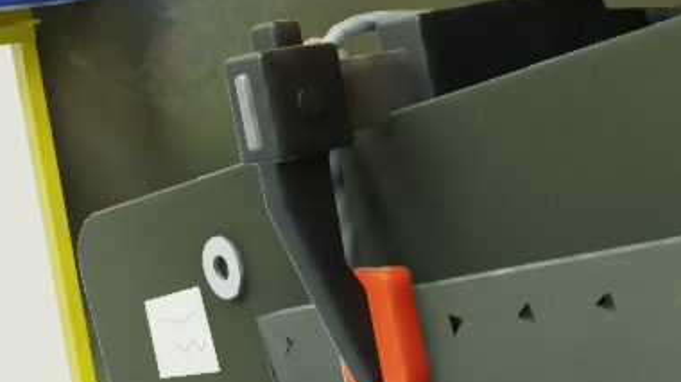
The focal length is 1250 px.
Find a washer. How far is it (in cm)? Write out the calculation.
Position in the image: (210, 271)
Edges: (223, 236), (223, 297)
Size in pixels = 297 - 236 = 61 px
True size: about 2.1 cm
Depth = focal length * true size / size in pixels = 1250 * 2.1 / 61 = 43.0 cm
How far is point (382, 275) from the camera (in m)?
0.317
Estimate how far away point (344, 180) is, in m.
0.351
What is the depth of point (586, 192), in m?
0.289
